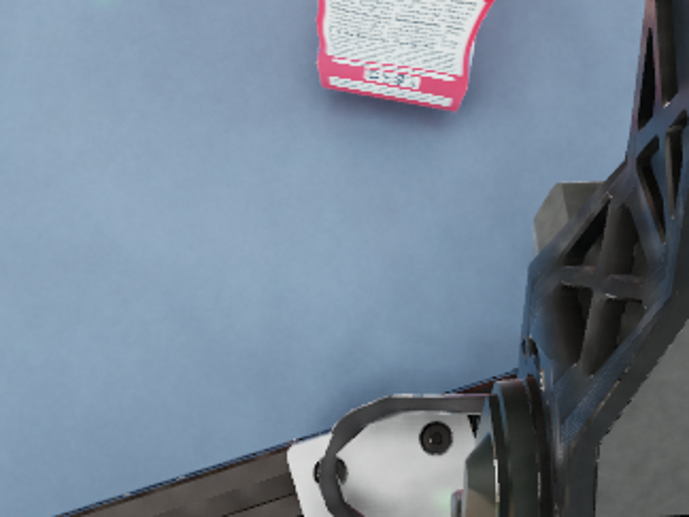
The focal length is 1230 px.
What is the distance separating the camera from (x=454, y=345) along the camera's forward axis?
36.4 centimetres

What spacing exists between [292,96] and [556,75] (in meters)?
0.080

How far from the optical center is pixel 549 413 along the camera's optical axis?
8.59 inches

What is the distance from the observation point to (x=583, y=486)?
20.1 centimetres

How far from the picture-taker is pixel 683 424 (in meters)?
0.196

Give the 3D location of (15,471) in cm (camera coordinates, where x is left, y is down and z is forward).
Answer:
(9.3, 6.0, 36.4)

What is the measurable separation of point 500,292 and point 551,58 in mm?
73

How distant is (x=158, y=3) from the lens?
1.219ft

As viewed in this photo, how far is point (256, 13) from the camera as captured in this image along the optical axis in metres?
0.371

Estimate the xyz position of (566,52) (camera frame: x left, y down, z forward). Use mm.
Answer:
(-68, -63, 369)

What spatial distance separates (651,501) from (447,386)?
161mm

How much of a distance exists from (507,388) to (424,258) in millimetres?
136

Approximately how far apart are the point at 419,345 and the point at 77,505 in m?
0.107

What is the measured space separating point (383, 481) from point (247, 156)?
0.104 meters

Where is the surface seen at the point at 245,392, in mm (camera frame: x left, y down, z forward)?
(28, 39, 364)

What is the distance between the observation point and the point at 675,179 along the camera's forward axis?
0.181 m

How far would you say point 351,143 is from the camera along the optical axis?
0.368 metres

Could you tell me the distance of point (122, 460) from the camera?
36.4 centimetres
